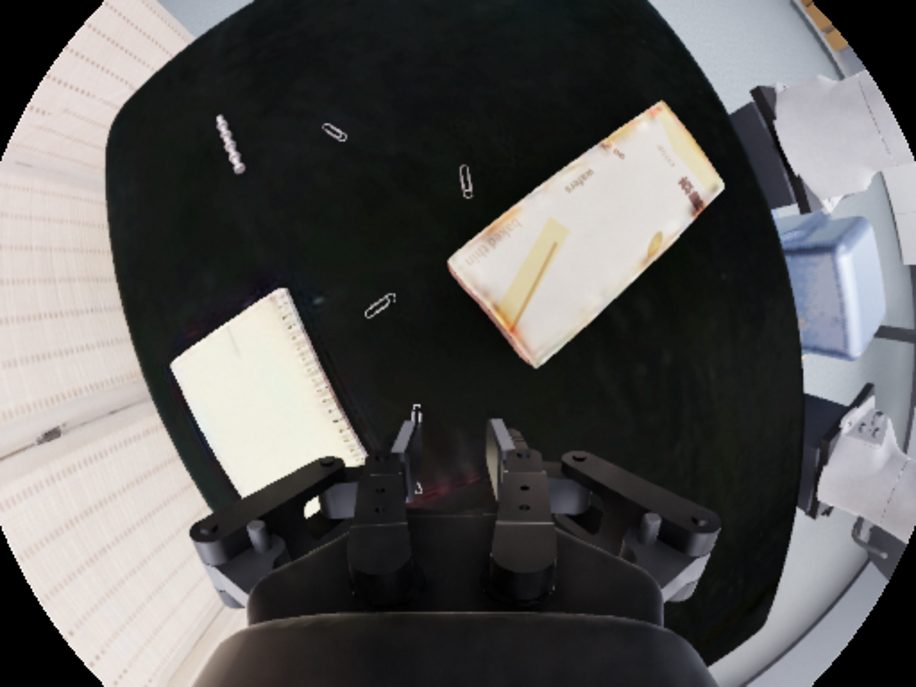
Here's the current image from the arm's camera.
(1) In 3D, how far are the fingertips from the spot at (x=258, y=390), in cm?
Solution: roughly 19.6 centimetres
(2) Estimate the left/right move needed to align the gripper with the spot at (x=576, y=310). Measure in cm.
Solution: 7.8 centimetres to the right, more or less.
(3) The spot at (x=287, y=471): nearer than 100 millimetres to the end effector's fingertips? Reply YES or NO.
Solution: NO
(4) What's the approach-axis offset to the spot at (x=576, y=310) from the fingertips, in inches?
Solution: Approx. 2.6 inches.
